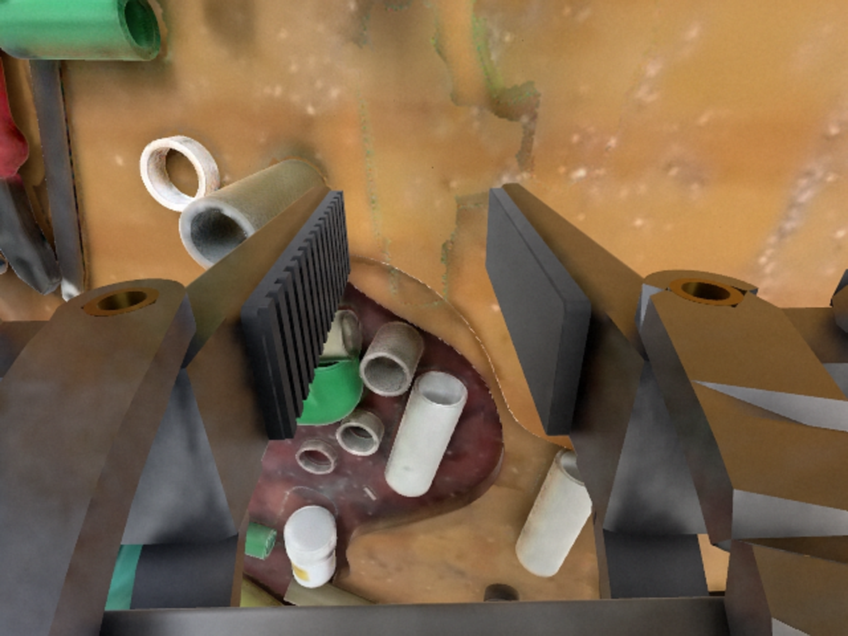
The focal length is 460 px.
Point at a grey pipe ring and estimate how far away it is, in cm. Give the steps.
Position in the image: (369, 422)
Endpoints: (340, 422), (380, 442)
Span in the image = sqrt((380 - 340)^2 + (442 - 422)^2) = 45 px
Real span: about 2.4 cm
Depth = focal length * real span / span in the image = 460 * 2.4 / 45 = 24.5 cm
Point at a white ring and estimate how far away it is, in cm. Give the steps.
Position in the image: (191, 147)
Endpoints: (147, 188), (207, 151)
Span in the image = sqrt((207 - 147)^2 + (188 - 151)^2) = 70 px
Real span: about 2.9 cm
Depth = focal length * real span / span in the image = 460 * 2.9 / 70 = 19.1 cm
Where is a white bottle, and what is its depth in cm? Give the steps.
Position in the image: (306, 541)
Endpoints: (286, 546), (335, 546)
Span in the image = 335 - 286 = 49 px
Real span: about 3.1 cm
Depth = focal length * real span / span in the image = 460 * 3.1 / 49 = 29.1 cm
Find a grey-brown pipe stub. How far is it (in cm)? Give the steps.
Position in the image: (387, 366)
Endpoints: (378, 393), (403, 323)
Span in the image = sqrt((403 - 378)^2 + (393 - 323)^2) = 74 px
Real span: about 3.5 cm
Depth = focal length * real span / span in the image = 460 * 3.5 / 74 = 21.8 cm
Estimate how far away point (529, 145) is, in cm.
15.7
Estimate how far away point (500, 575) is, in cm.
29.2
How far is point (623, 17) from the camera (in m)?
0.134
